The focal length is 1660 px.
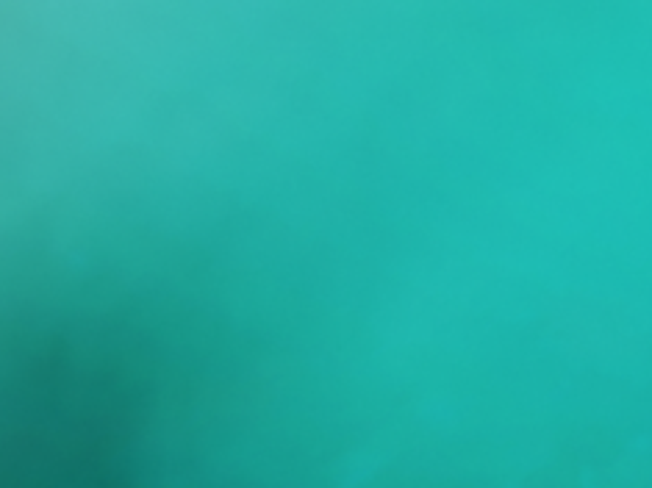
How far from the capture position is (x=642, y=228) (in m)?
0.215

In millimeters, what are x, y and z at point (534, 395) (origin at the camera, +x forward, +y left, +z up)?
(226, -28, -21)

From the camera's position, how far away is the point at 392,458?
0.230 metres

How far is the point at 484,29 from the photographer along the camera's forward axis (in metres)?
0.202

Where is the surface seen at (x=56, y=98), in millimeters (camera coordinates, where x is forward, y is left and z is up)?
(203, 33, 18)

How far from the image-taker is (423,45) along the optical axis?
202 millimetres

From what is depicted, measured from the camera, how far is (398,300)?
21.9 cm

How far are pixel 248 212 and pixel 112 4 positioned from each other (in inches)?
1.26

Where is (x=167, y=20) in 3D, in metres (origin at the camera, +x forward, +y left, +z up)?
(0.199, 0.019, 0.027)

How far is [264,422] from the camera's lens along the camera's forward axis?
22.6 cm

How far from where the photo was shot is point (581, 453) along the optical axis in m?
0.231

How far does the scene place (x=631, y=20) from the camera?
0.663 feet

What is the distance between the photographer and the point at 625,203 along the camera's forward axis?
0.701 feet
